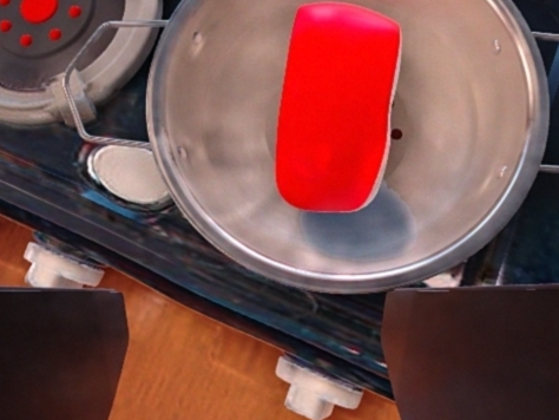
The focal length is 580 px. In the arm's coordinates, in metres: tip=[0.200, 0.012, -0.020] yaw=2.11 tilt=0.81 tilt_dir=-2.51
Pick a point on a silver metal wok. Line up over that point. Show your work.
Silver metal wok: at (449, 24)
Spot straight below the gripper: (278, 322)
Error right in the picture ~ 0.050 m
Error up in the picture ~ 0.080 m
Picture right, in the arm's axes = (cos(yaw), sin(yaw)) = (cos(2.11), sin(2.11)) = (-0.513, 0.858)
Picture up, in the arm's axes = (-sin(yaw), cos(yaw)) = (-0.858, -0.513)
Move = error right * picture right + error up * picture up = 0.050 * (-0.513, 0.858) + 0.080 * (-0.858, -0.513) = (-0.094, 0.002) m
Goal = tip + move = (0.200, 0.012) + (-0.094, 0.002) = (0.106, 0.014) m
Distance to move = sqrt((-0.094)**2 + 0.002**2) = 0.094 m
Already lined up (within 0.02 m)? 0.094 >= 0.02, so no
